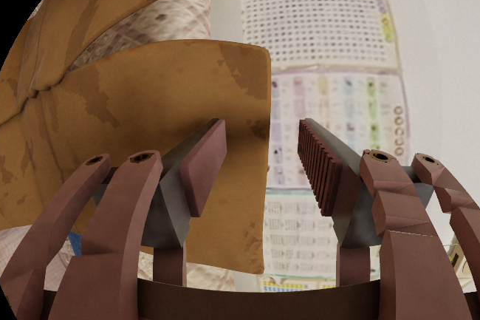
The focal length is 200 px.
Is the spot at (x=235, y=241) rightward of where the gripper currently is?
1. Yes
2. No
2
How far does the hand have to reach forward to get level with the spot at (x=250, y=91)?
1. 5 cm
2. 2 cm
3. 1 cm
2
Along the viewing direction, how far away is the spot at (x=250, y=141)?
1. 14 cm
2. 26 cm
1
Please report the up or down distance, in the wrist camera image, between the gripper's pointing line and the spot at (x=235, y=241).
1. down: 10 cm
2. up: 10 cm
1
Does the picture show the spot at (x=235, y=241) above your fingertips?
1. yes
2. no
2
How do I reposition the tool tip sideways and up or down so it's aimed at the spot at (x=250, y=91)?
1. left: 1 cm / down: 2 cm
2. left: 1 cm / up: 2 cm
2
